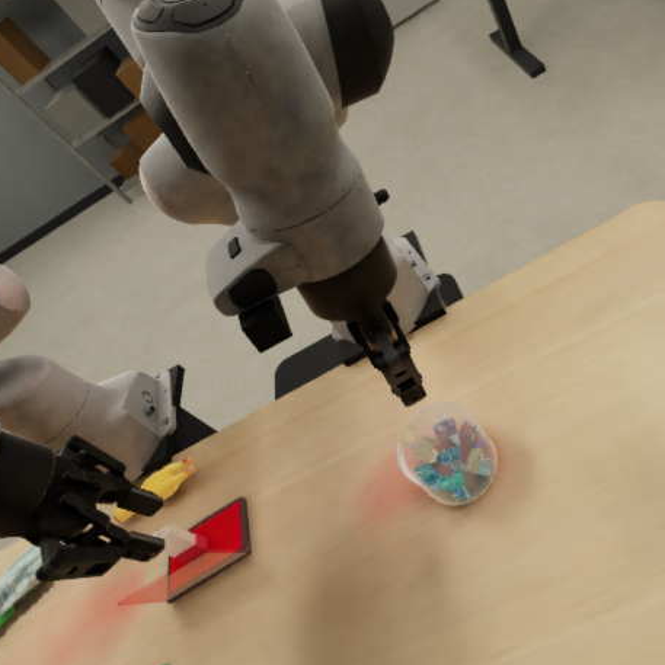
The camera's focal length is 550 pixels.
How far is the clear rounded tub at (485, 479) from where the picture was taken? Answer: About 0.586 m
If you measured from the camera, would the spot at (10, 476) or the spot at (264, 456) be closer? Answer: The spot at (10, 476)
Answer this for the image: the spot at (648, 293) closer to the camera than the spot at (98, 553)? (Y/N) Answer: N
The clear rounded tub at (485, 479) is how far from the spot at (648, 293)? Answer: About 0.294 m
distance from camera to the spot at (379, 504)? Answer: About 0.667 m
